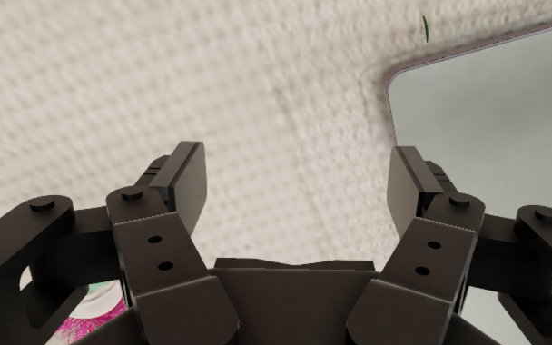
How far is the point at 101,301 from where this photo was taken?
10.60 inches

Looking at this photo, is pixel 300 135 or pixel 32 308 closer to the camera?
pixel 32 308

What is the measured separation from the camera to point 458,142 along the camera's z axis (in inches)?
9.38

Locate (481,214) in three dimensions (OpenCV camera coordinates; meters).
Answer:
(0.047, 0.010, 0.104)

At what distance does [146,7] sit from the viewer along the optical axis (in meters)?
0.21

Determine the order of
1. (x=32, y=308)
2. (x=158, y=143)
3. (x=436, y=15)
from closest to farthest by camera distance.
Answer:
(x=32, y=308)
(x=436, y=15)
(x=158, y=143)

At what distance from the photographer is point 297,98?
240mm

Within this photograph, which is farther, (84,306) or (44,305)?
(84,306)

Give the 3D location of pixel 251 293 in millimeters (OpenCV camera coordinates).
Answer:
(-4, 21, 81)

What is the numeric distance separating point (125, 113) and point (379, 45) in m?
0.13

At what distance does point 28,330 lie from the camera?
97mm

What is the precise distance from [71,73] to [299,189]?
0.429 ft

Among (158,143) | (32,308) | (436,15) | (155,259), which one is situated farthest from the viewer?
(158,143)

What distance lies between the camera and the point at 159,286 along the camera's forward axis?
0.242 ft

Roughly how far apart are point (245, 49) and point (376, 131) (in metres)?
0.08

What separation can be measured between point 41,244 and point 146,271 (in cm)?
3.5

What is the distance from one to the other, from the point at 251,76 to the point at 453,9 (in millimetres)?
102

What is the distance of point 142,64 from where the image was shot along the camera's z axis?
0.742ft

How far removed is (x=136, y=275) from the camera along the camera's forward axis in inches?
3.01

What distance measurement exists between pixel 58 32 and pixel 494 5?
7.99 inches

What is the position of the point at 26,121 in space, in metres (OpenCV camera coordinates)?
(-0.124, -0.026, 0.241)

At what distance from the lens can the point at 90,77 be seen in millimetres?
229

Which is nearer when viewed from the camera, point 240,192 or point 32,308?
point 32,308
